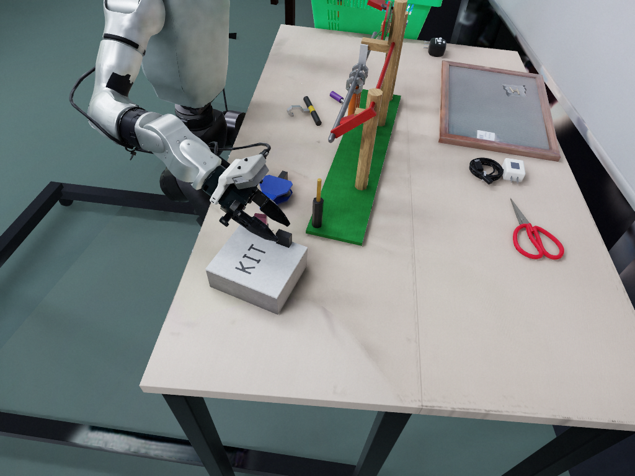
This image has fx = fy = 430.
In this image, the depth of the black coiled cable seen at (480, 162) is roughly 93.7 cm.
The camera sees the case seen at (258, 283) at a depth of 66.4 cm.
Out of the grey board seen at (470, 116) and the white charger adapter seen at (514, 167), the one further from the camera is the grey board.
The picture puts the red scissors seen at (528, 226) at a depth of 82.7 cm.
